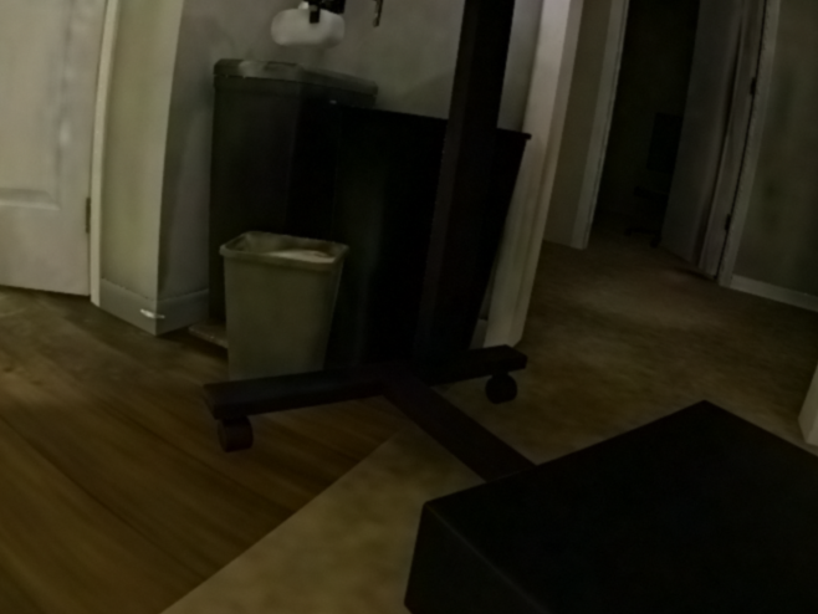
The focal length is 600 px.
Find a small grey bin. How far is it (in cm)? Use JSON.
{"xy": [261, 306], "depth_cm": 105.1}
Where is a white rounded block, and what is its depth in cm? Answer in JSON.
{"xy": [290, 32], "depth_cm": 123.6}
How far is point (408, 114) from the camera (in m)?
1.077
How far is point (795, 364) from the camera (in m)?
1.724
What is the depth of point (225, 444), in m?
0.863
